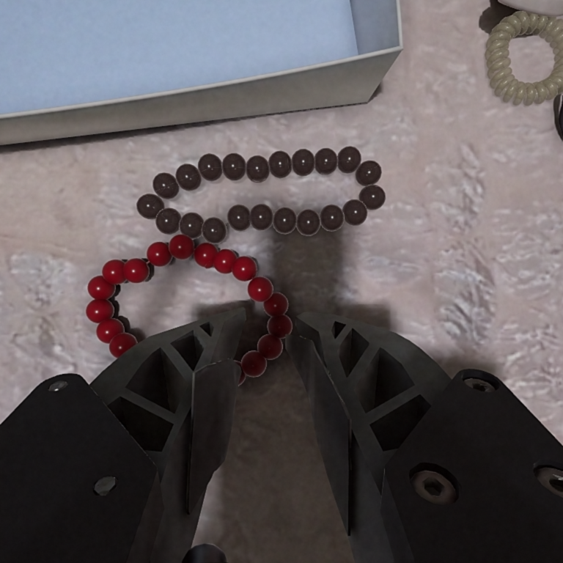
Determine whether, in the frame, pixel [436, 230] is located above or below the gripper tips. above
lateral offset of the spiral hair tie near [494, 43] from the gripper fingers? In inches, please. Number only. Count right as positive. 3.7
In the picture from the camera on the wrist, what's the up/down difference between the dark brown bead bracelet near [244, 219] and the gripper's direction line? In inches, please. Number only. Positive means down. -1.3
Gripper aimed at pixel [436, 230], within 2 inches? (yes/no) no
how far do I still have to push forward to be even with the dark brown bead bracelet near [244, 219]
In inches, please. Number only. 1.2
